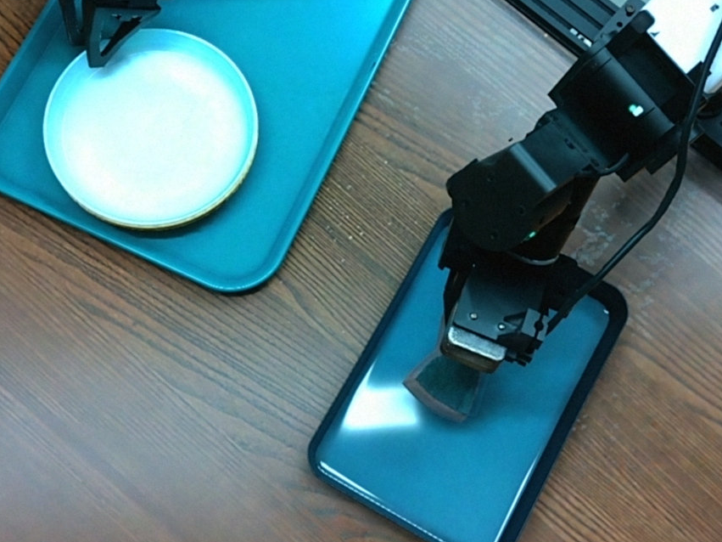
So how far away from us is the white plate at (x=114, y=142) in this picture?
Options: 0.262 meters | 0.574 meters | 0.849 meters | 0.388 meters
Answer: 0.849 meters
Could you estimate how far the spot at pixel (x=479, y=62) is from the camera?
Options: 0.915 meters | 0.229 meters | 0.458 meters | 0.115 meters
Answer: 0.915 meters
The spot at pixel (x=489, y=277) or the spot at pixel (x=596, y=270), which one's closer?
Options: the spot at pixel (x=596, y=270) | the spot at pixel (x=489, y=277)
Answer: the spot at pixel (x=489, y=277)
